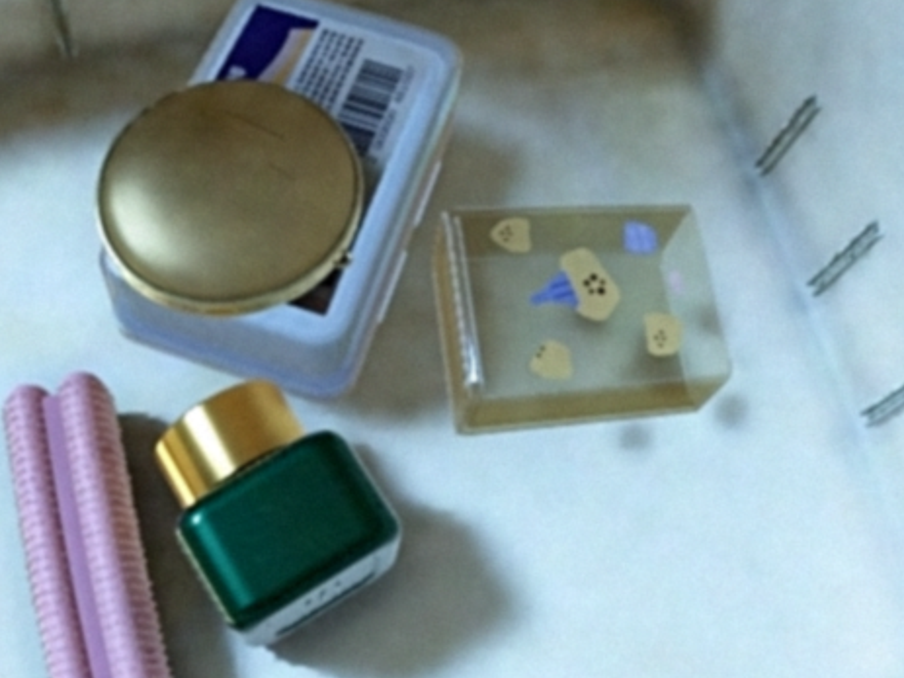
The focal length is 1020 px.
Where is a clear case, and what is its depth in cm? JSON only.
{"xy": [588, 311], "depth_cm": 22.3}
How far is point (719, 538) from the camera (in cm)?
24.2
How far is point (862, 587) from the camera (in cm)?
24.4
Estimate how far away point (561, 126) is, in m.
0.276
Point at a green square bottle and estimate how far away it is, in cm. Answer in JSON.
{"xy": [280, 510], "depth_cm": 18.6}
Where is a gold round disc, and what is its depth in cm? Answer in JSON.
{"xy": [213, 217], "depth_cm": 19.2}
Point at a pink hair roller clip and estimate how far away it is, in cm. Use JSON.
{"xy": [108, 645], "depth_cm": 18.7}
